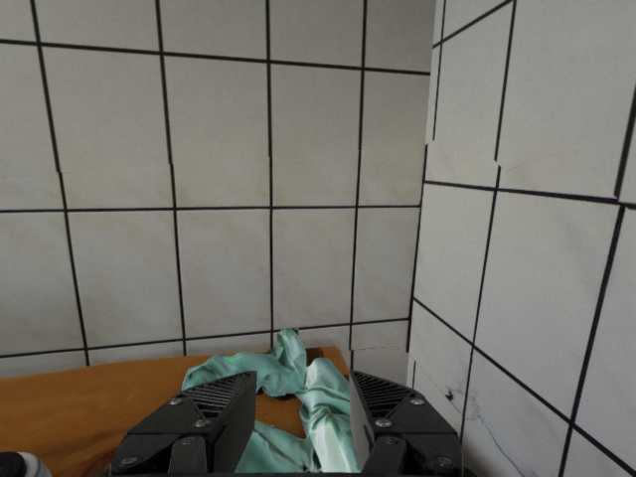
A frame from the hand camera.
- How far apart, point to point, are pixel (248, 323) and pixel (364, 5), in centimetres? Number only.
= 79.6
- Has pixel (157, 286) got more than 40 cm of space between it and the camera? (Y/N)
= Y
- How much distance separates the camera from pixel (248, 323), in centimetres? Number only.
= 85.0
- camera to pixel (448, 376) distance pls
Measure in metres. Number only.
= 0.784
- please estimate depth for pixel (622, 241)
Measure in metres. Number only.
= 0.413
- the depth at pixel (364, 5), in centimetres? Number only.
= 74.7
